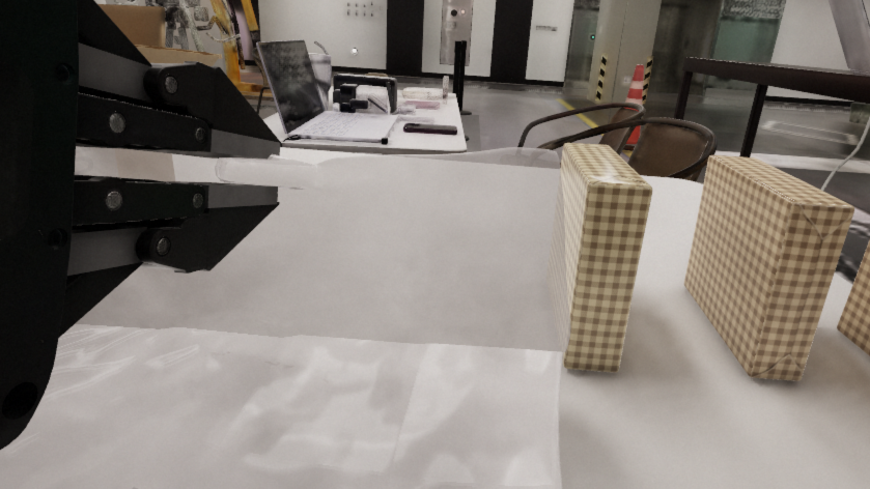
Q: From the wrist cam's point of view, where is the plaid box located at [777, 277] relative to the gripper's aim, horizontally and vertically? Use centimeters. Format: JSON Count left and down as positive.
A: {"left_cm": -22.1, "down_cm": 4.9}
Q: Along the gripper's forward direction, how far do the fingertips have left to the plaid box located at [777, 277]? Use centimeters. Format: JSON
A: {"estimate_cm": 10.3}
